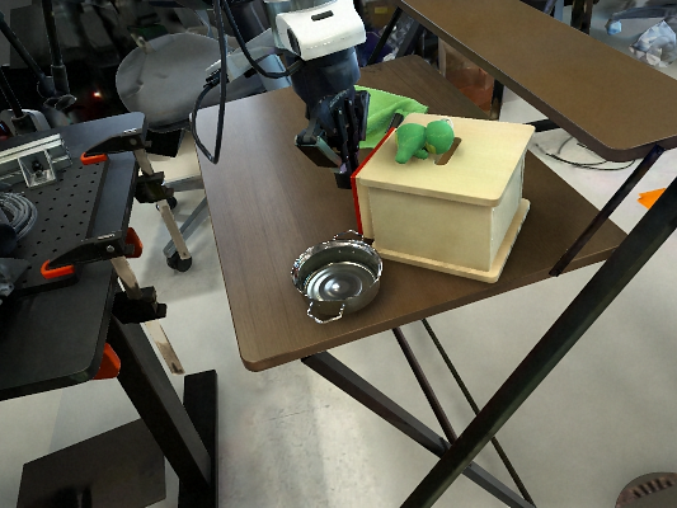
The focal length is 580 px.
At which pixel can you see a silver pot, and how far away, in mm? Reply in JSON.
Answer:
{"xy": [321, 273], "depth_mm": 668}

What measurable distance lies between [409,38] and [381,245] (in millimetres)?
598

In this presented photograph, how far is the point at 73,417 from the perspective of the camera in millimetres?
1461

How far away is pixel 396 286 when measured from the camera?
2.089 ft

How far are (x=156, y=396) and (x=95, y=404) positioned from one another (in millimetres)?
591

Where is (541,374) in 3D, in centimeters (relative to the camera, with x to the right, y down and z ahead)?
(24.2, 14.3, 68.7)

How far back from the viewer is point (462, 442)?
771mm

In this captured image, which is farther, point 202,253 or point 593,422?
point 202,253

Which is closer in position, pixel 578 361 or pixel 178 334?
pixel 578 361

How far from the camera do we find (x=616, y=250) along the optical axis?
0.631 metres

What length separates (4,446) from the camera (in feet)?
4.671

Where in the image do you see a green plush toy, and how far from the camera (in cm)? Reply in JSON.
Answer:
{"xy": [412, 139], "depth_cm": 60.8}

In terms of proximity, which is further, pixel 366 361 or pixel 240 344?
pixel 366 361

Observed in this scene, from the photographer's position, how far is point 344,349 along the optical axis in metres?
1.496

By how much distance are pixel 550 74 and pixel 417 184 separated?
24.9 cm

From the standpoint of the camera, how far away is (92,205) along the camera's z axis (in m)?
0.789

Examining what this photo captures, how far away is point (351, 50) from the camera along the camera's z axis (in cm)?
60.7

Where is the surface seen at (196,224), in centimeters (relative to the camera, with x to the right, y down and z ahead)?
(-44.9, -9.4, 181.9)

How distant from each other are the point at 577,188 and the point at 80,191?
1.543 meters
